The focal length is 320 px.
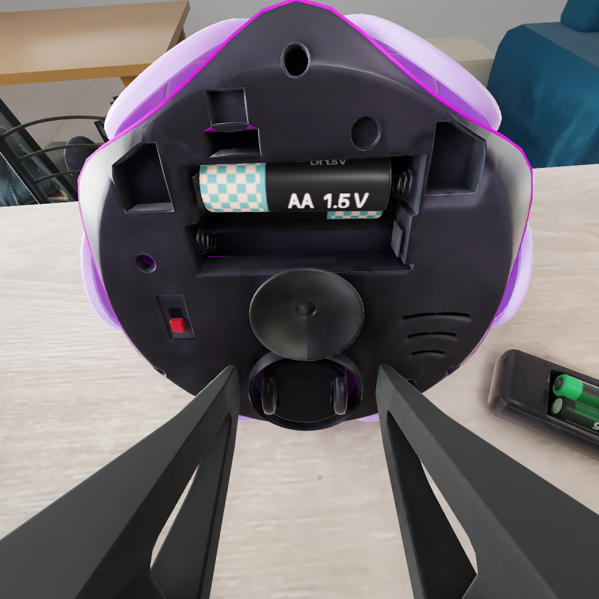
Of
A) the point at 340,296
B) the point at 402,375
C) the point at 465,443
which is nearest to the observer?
the point at 465,443

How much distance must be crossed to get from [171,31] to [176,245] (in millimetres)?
1850

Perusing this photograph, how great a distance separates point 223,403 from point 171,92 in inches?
3.80

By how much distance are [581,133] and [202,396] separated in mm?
2034

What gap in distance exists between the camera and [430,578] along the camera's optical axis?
0.251ft

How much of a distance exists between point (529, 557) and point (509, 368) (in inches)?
5.10

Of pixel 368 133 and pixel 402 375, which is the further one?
pixel 402 375

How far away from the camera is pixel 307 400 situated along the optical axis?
11.9 centimetres

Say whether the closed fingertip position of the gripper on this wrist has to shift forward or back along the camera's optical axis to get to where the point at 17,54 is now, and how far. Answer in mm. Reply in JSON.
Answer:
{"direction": "forward", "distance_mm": 1194}

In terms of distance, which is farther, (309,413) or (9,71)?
(9,71)

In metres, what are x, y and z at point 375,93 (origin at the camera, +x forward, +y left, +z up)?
(0.069, -0.016, 0.044)

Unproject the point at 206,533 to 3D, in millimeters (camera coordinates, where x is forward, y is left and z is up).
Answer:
(83, 24, -60)

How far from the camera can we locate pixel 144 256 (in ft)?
0.32

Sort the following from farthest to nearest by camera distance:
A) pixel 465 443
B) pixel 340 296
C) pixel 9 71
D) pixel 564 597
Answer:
pixel 9 71
pixel 340 296
pixel 465 443
pixel 564 597

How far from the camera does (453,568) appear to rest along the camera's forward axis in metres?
0.08

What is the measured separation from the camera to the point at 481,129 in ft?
0.25

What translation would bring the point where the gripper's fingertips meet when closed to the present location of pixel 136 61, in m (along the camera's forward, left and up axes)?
(1.096, 0.615, 0.921)

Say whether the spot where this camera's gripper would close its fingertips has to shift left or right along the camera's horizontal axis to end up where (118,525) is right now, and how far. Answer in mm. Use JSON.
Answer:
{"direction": "left", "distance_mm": 29}

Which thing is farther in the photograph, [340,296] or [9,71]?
[9,71]

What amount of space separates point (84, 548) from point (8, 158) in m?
0.79

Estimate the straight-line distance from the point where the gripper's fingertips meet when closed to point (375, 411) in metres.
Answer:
0.04

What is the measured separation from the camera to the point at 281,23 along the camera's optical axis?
68mm

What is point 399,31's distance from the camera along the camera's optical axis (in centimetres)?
6.8

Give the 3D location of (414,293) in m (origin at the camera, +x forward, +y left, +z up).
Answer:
(0.096, -0.034, 0.002)

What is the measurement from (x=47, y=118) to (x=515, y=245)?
74.8cm

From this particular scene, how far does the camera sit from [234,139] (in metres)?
0.08

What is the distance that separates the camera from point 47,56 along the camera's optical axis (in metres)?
1.28
